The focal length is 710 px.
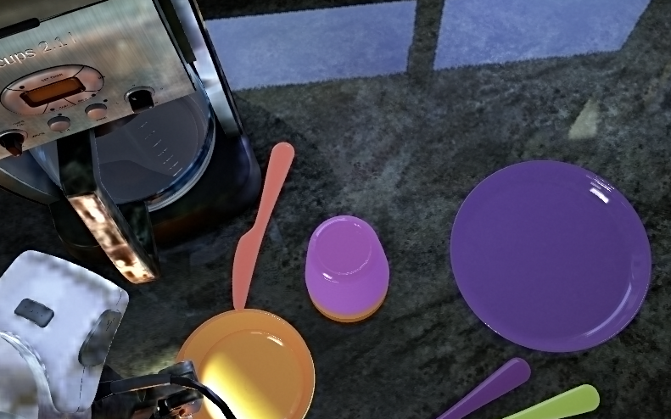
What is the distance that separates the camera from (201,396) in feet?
1.52

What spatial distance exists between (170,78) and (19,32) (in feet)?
0.33

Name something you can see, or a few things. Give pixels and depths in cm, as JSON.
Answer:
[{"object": "purple plate", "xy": [510, 241], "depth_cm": 67.7}, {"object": "red utensil", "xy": [242, 255], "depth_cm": 68.0}, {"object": "green utensil", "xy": [587, 402], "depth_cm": 61.8}, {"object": "purple plastic knife", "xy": [495, 384], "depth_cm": 62.6}]

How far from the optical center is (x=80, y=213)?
0.51 meters

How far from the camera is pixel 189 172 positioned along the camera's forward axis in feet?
2.06

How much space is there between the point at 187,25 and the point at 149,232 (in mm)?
218

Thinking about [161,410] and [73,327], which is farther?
[161,410]

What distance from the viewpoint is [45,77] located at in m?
0.42

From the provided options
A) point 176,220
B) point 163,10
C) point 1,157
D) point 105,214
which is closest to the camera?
point 163,10

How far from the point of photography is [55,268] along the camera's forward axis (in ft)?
1.26

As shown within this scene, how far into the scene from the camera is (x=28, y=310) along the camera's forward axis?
0.37 m

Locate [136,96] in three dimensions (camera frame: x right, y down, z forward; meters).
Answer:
(-0.129, -0.074, 0.467)

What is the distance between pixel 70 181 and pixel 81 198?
1.4 cm

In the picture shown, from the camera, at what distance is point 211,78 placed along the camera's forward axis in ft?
1.77

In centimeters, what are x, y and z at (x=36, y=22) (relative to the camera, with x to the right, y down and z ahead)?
(-16.1, -10.0, 38.8)

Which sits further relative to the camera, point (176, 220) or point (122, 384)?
point (176, 220)

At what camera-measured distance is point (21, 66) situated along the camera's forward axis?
16.08 inches
